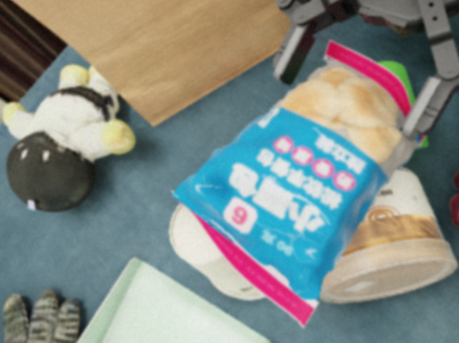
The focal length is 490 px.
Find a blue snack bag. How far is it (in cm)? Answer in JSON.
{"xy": [305, 178], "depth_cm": 26.4}
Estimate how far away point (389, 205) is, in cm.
29.0
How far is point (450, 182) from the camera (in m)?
0.35
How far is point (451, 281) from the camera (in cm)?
32.9
